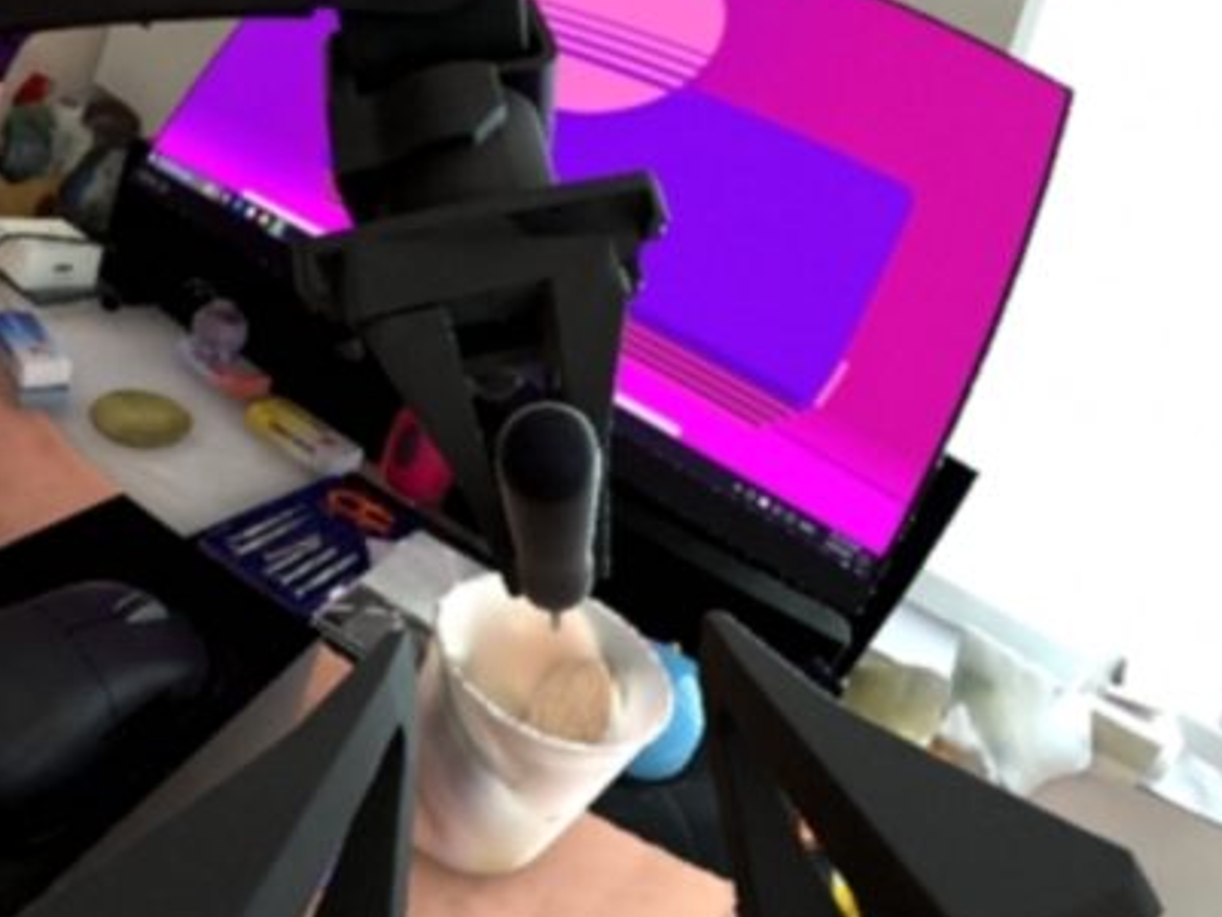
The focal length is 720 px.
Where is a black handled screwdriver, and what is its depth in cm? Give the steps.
Pixel: (547, 528)
Edge pixels: (509, 517), (594, 517)
Span in the image = 594 - 509 = 85 px
True span ≈ 1.8 cm
Depth = focal length * true span / span in the image = 720 * 1.8 / 85 = 15.2 cm
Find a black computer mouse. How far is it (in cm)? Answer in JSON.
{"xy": [47, 668], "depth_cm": 16.9}
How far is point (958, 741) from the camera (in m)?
0.39
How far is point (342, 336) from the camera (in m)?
0.22
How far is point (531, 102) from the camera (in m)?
0.22
